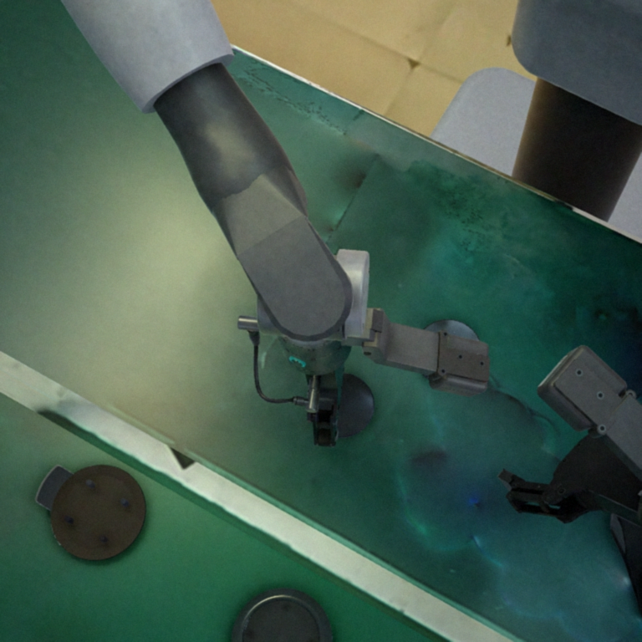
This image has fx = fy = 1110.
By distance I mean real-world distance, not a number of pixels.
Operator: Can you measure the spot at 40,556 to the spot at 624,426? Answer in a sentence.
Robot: The distance from the spot at 40,556 to the spot at 624,426 is 0.559 metres.
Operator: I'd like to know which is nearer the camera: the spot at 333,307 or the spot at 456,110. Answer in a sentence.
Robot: In the comparison between the spot at 333,307 and the spot at 456,110, the closer to the camera is the spot at 333,307.
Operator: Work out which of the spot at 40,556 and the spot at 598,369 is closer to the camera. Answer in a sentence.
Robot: Of the spot at 40,556 and the spot at 598,369, nearest the camera position is the spot at 598,369.
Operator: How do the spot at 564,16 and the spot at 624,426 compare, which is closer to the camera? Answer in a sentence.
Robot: In this photo, of the spot at 564,16 and the spot at 624,426, the one closer to the camera is the spot at 624,426.
